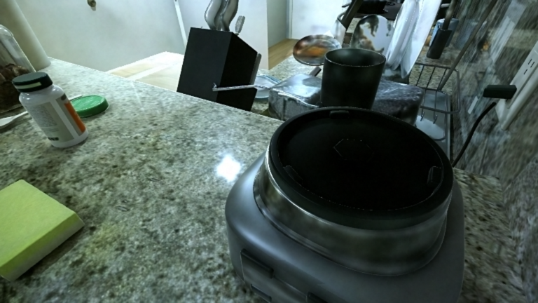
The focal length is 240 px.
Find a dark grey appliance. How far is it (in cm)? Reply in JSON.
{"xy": [310, 214], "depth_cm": 13.3}
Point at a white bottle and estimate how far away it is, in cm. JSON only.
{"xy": [51, 120], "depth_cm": 34.4}
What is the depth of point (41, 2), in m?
1.559
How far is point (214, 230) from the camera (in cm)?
25.2
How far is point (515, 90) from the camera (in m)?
0.309
